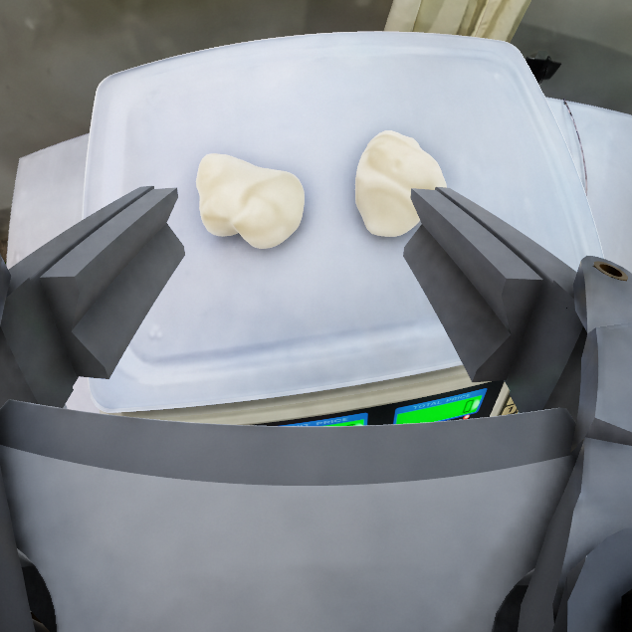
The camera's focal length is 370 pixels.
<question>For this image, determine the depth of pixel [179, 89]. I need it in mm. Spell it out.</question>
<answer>two hundred one millimetres</answer>
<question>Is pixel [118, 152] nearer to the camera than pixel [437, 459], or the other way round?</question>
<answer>pixel [437, 459]</answer>
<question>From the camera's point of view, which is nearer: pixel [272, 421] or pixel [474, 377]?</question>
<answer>pixel [474, 377]</answer>
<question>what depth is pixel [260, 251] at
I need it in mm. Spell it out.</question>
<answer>one hundred eighty-nine millimetres</answer>
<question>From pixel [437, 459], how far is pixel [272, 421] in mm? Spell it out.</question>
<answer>one hundred ninety-two millimetres</answer>
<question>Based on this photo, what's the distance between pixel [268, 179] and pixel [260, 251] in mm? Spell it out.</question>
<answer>thirty-eight millimetres</answer>
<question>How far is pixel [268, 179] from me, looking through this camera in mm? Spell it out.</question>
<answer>one hundred seventy millimetres</answer>
